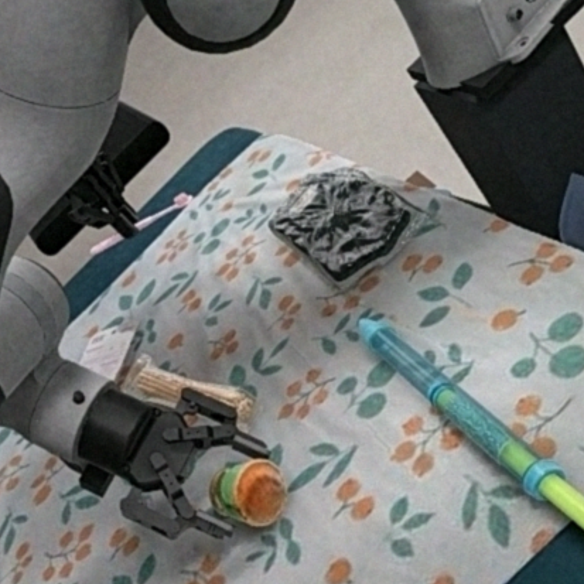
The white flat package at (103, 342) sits 123.1 cm from the camera.
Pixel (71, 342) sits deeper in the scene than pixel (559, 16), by 23.1 cm.
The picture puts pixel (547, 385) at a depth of 74.4 cm.
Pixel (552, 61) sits 113.0 cm from the camera.
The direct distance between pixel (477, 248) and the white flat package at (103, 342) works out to 55.9 cm.
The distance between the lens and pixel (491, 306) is 84.7 cm.
